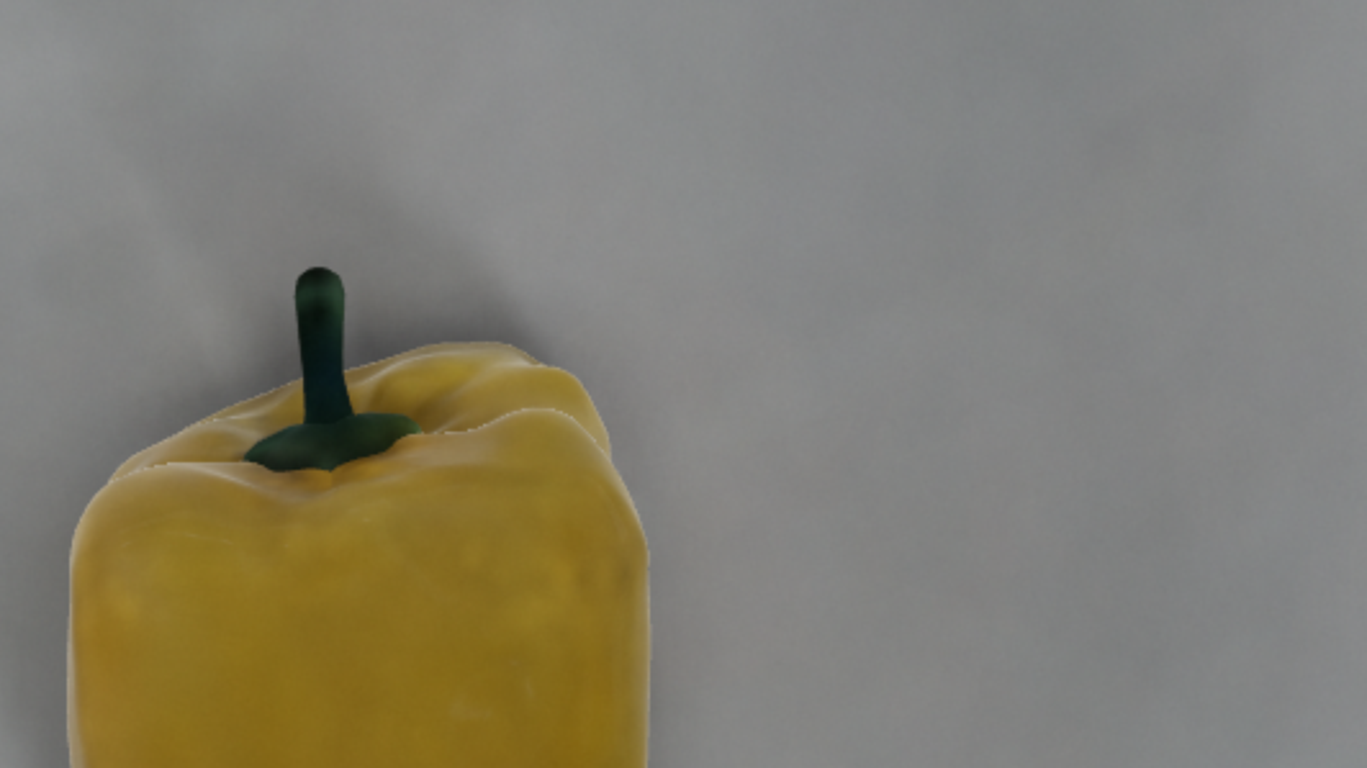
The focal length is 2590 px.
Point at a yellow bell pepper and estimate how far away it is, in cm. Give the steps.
Location: (409, 648)
Edge pixels: (67, 706), (650, 706)
Span in pixels = 650 - 67 = 583 px
Real span ≈ 6.2 cm
Distance = focal length * real span / span in pixels = 2590 * 6.2 / 583 = 27.5 cm
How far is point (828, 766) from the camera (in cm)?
34.1
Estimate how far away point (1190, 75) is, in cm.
32.5
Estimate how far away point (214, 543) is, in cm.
27.3
